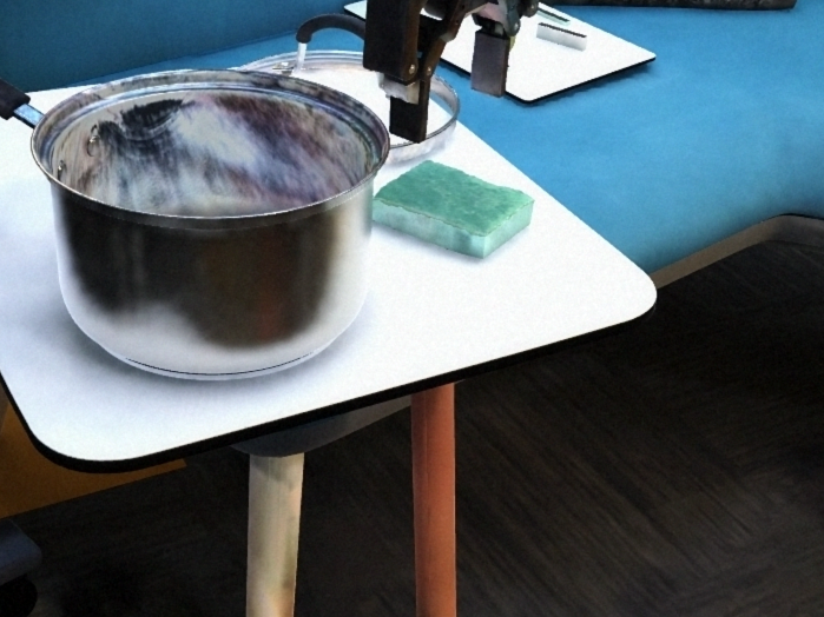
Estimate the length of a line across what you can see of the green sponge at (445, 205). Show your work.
Real span ≈ 8.6 cm
Endpoints: (385, 185), (519, 231)
Apparent span = √((519 - 385)² + (231 - 185)²) = 142 px
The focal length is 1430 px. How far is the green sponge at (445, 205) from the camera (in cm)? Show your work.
Distance = focal length × real span / apparent span = 1430 × 8.6 / 142 = 86.6 cm
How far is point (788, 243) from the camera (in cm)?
151.5
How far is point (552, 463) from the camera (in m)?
1.692
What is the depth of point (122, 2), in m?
1.430
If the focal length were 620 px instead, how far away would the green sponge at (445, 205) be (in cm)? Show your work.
Distance = focal length × real span / apparent span = 620 × 8.6 / 142 = 37.5 cm
